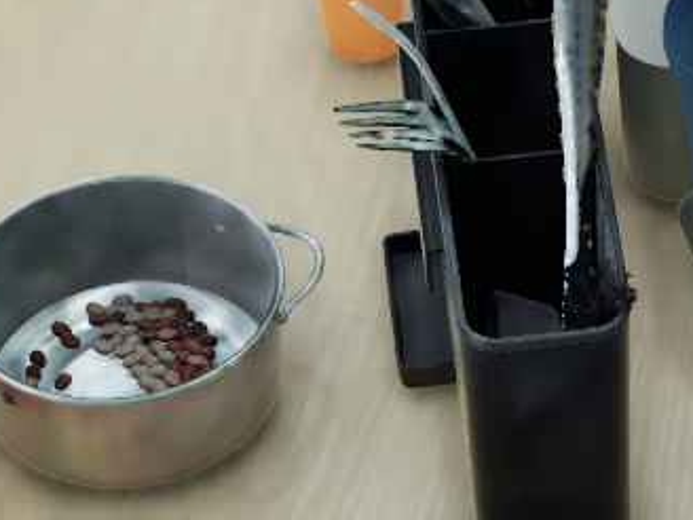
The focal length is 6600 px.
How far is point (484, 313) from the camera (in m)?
2.432
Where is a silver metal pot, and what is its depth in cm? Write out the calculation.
Position in the image: (163, 440)
Edges: (57, 479), (182, 177)
Size in pixels = √((182 - 57)² + (479 - 177)²) = 327 px
Actual size ≈ 12.8 cm
Distance from the camera = focal length × actual size / size in pixels = 6600 × 12.8 / 327 = 258.3 cm
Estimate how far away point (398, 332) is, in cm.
246.3
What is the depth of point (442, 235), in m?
2.384
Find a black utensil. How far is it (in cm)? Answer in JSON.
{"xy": [472, 13], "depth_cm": 244.5}
